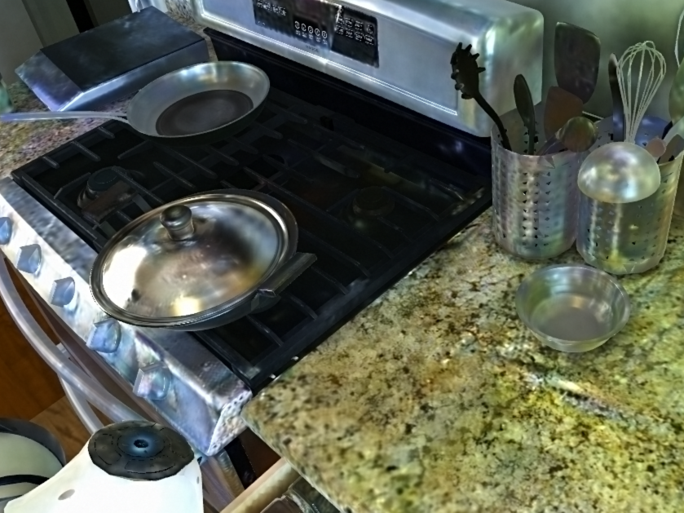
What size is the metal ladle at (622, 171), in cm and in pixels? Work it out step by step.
Real size ~ 8.4 cm
Opposite edges: (578, 179), (657, 166)
Apparent size = sqrt((657 - 578)**2 + (179 - 166)**2) = 80 px
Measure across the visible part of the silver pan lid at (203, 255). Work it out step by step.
Real size ~ 26.8 cm
Opposite edges: (91, 293), (288, 227)
Apparent size = sqrt((288 - 91)**2 + (293 - 227)**2) = 208 px
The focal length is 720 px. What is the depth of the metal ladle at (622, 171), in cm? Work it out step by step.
Depth = focal length * real size / apparent size = 720 * 8.4 / 80 = 75.6 cm
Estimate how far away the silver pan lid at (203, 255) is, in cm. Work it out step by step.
Depth = focal length * real size / apparent size = 720 * 26.8 / 208 = 92.8 cm
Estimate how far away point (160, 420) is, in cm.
103.6
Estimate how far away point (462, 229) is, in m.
1.091
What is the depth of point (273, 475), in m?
0.903
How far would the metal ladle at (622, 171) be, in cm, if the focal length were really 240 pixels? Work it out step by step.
Depth = focal length * real size / apparent size = 240 * 8.4 / 80 = 25.2 cm
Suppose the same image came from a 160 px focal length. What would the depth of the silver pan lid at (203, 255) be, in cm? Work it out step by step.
Depth = focal length * real size / apparent size = 160 * 26.8 / 208 = 20.6 cm
